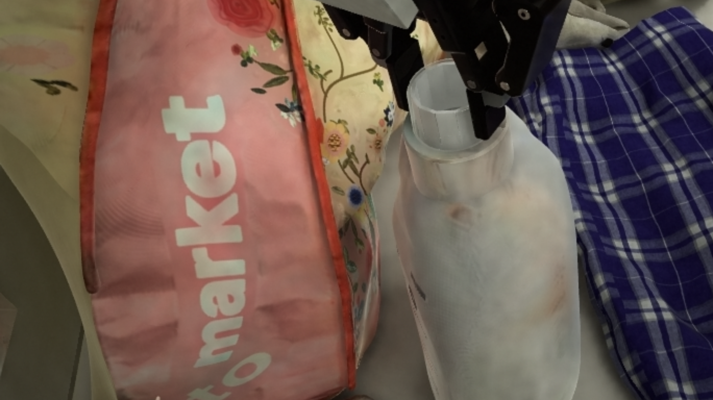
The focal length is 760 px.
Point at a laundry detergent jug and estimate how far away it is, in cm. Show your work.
Position in the image: (486, 279)
Edges: (404, 279), (577, 270)
Apparent size = sqrt((577 - 404)^2 + (279 - 270)^2) = 173 px
Physical size: about 10.3 cm
Distance from the camera = focal length * physical size / apparent size = 760 * 10.3 / 173 = 45.2 cm
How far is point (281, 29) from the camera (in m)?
0.57
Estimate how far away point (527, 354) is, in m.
0.44
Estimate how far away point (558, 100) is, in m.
0.75
